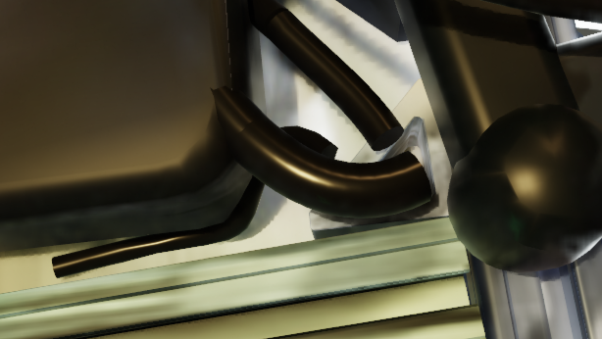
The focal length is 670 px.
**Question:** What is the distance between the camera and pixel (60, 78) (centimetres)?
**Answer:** roughly 17.3 cm

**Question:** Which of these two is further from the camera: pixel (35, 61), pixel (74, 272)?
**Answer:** pixel (74, 272)

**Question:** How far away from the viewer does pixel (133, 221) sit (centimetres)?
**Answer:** roughly 18.5 cm

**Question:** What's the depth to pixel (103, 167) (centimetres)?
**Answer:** roughly 16.6 cm

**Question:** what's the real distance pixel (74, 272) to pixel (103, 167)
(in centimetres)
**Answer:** roughly 5.8 cm

